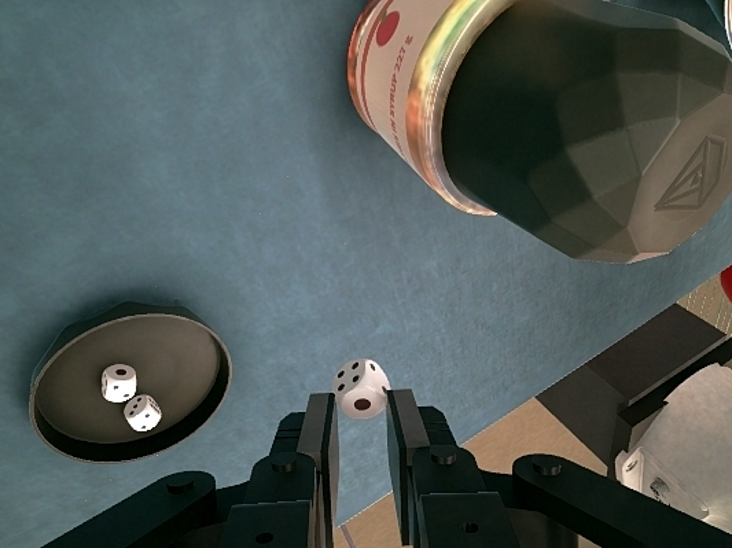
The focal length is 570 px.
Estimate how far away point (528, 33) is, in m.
0.17
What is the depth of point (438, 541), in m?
0.08
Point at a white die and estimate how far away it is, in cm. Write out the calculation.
Position in the image: (357, 379)
Opposite edges: (343, 365), (379, 413)
Size in pixels = √((379 - 343)² + (413 - 365)²) = 60 px
Actual size ≈ 1.6 cm
Depth = focal length · actual size / size in pixels = 570 · 1.6 / 60 = 15.2 cm
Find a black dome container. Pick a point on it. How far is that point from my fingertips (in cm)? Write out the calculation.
Where the fingertips would meet: at (362, 436), depth ≈ 14.8 cm
Black dome container: at (559, 120), depth ≈ 14.9 cm
Forward = object depth - fingertip depth = 14.9 - 14.8 = 0.1 cm
Right of the fingertips ≈ 5.1 cm
Down from the fingertips ≈ -8.2 cm
Straight-line distance = √(forward² + right² + down²) = √(0.1² + 5.1² + (-8.2)²) = 9.7 cm
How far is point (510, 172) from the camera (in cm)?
16.5
